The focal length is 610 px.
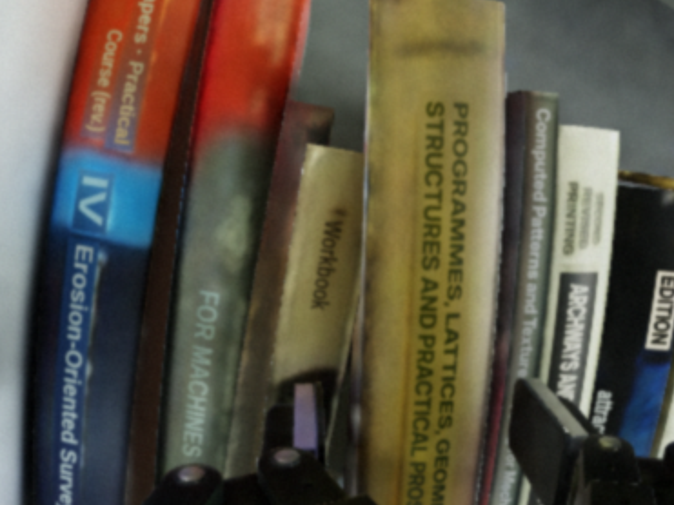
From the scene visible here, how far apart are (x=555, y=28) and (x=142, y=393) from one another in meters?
0.305

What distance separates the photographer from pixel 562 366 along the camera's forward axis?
185 mm

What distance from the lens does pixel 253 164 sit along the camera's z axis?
0.177 meters

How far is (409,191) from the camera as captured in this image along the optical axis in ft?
0.405

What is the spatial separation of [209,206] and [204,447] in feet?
0.263

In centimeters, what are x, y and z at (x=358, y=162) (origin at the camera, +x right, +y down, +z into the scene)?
(0.6, -2.5, 17.0)

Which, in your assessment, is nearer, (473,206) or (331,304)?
(473,206)

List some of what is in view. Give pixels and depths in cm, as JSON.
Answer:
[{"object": "olive brown book", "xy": [404, 295], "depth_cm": 12.7}]

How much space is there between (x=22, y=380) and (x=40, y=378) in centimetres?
1.0

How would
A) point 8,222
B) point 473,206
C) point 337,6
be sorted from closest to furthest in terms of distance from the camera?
point 473,206, point 8,222, point 337,6

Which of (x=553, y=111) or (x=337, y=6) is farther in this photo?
(x=337, y=6)

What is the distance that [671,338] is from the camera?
18.9 cm

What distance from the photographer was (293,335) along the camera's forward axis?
0.579 ft

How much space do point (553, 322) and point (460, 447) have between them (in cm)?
6.7

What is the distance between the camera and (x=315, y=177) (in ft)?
0.559

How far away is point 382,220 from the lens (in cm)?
12.5

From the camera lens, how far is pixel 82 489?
19.4 cm

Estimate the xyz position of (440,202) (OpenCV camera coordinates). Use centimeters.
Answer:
(2.1, -1.0, 12.4)
